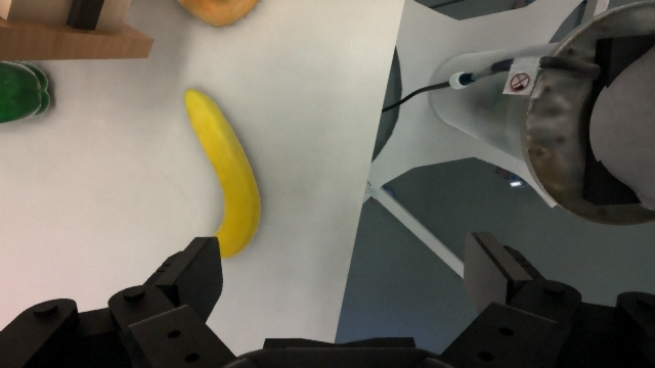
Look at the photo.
[INFO] shift to point the jaws at the yellow banana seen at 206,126: Left: 0.138 meters, then up: 0.010 meters
[INFO] vertical end effector jog to point 250,55 in wrist frame: Up: 0.079 meters
[INFO] fingers closest to point 193,188 or point 67,140: Point 193,188
[INFO] gripper approach distance the yellow banana: 0.281 meters
[INFO] point 250,55 left/right of gripper: Left
